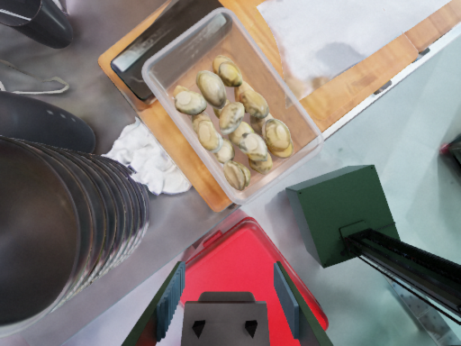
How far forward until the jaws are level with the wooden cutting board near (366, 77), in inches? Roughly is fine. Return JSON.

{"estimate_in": 5}

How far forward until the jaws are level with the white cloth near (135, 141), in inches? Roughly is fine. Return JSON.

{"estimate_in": 6}

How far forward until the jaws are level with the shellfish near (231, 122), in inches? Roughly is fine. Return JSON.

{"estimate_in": 4}

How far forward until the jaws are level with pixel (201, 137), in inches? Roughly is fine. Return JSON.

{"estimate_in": 4}

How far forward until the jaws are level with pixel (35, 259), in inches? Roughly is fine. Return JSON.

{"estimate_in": 2}

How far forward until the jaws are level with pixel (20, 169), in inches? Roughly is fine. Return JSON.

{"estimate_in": 2}

